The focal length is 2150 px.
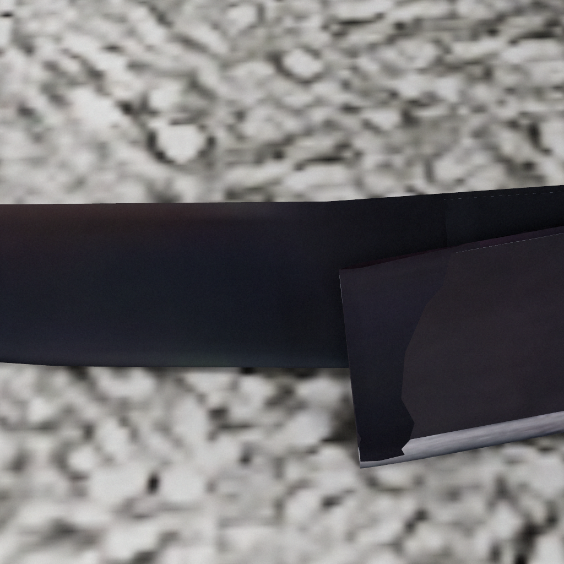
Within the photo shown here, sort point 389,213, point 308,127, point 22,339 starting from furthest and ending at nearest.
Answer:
1. point 308,127
2. point 22,339
3. point 389,213

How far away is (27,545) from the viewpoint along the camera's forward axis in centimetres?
54.8

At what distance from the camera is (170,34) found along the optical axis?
0.701m

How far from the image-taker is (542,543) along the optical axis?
1.771ft

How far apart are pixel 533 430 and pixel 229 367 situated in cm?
8.6

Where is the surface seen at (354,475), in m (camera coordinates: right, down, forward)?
(0.019, 0.050, 0.559)

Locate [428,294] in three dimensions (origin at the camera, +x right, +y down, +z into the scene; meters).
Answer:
(0.036, 0.003, 0.530)

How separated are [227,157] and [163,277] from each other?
95 millimetres

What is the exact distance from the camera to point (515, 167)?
0.644m

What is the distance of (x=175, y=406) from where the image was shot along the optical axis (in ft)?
1.904

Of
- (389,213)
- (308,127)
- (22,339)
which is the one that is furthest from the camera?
(308,127)

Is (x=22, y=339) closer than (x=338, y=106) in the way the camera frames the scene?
Yes

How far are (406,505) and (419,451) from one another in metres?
0.016

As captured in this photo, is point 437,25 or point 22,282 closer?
point 22,282

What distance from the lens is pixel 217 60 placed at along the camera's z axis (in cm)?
68.9

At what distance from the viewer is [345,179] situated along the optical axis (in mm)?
644

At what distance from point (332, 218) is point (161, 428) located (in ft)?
0.249

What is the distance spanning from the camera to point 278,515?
551 millimetres

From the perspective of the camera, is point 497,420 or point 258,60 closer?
point 497,420

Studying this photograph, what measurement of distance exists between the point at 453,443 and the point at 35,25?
23.2 cm

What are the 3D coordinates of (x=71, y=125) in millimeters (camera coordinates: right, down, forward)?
(-65, -49, 670)

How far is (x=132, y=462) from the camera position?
56.7cm

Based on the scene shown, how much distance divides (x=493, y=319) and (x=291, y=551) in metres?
0.077
